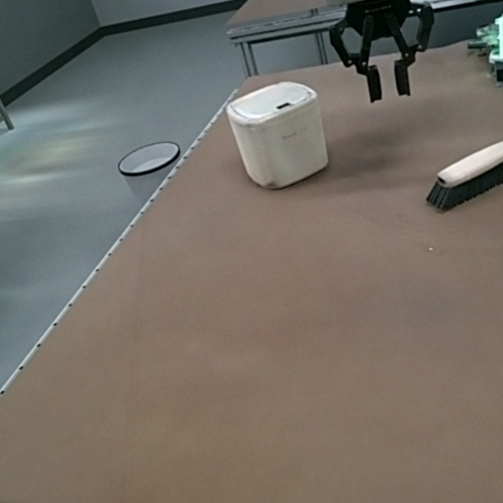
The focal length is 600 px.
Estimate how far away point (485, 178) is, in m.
0.83
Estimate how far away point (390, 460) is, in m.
0.53
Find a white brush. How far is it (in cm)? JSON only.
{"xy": [490, 170], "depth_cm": 82.8}
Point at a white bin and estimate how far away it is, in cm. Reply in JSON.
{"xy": [272, 114], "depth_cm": 91.8}
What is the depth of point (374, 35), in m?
0.78
